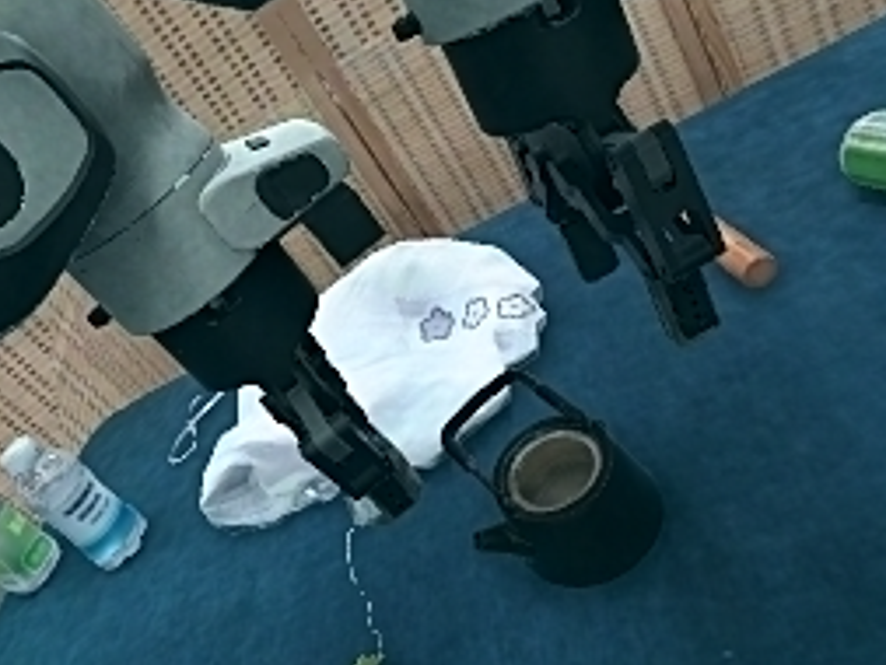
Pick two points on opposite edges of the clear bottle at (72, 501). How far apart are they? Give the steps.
Real span ≈ 13.3 cm
Endpoints: (33, 465), (131, 556)
Apparent span = √((131 − 33)² + (556 − 465)²) = 134 px
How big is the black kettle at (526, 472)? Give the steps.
Real span ≈ 14.0 cm
Endpoints: (460, 406), (626, 572)
Apparent span = √((626 − 460)² + (572 − 406)²) = 235 px
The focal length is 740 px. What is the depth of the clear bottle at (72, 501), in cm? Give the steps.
Depth = focal length × real span ÷ apparent span = 740 × 13.3 ÷ 134 = 73.4 cm
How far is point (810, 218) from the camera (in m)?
0.564
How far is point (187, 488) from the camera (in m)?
0.778
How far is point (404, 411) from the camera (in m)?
0.621
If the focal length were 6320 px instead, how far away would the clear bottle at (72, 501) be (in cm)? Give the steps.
Depth = focal length × real span ÷ apparent span = 6320 × 13.3 ÷ 134 = 627.3 cm
